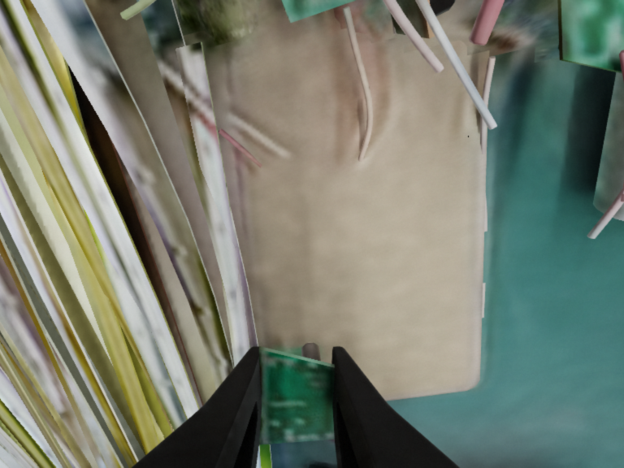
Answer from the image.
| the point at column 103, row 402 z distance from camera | 5.2 in |
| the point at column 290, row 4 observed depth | 3.1 in |
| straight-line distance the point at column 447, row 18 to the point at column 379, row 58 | 0.7 in |
